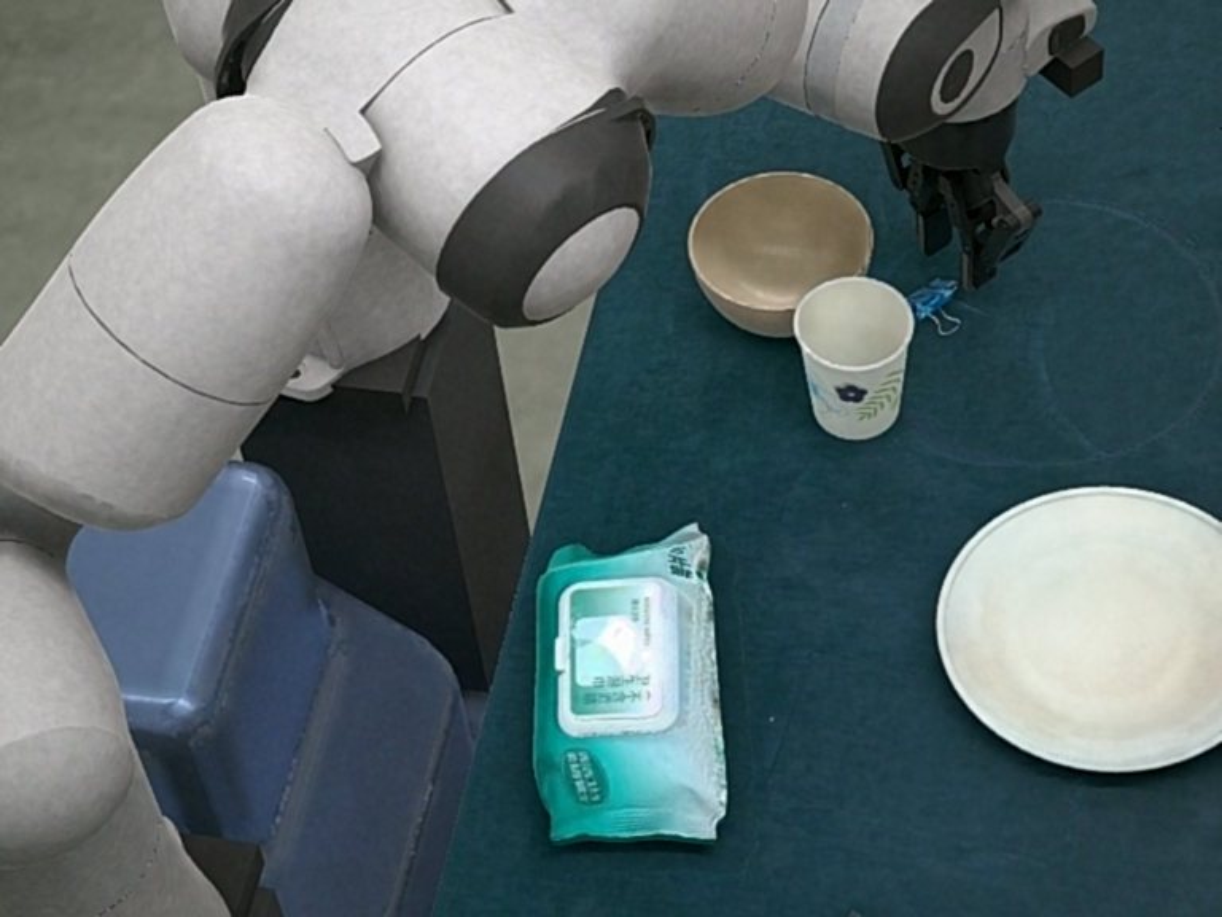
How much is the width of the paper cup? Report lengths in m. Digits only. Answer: 0.06
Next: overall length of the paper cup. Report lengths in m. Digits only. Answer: 0.10
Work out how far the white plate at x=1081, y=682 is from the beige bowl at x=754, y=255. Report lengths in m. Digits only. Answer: 0.38
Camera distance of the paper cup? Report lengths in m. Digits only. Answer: 1.79
